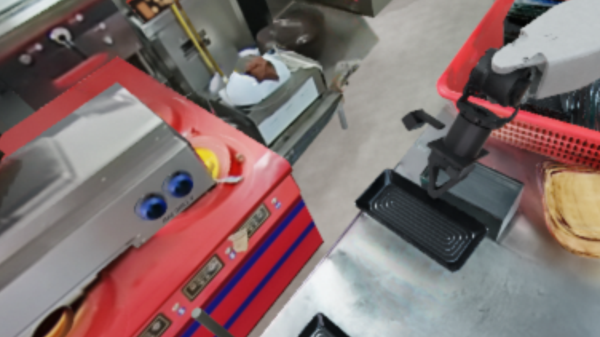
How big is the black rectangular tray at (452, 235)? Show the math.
True span ≈ 21.0 cm
Edge pixels: (372, 182), (473, 251)
Apparent span = √((473 − 372)² + (251 − 182)²) = 122 px
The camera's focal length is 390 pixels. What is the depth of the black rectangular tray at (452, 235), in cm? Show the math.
Distance = focal length × true span ÷ apparent span = 390 × 21.0 ÷ 122 = 67.1 cm
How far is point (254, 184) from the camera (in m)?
1.09
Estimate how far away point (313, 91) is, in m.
1.93
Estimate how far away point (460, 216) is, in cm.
65.1
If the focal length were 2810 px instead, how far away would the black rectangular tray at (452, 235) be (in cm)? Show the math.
Distance = focal length × true span ÷ apparent span = 2810 × 21.0 ÷ 122 = 483.7 cm
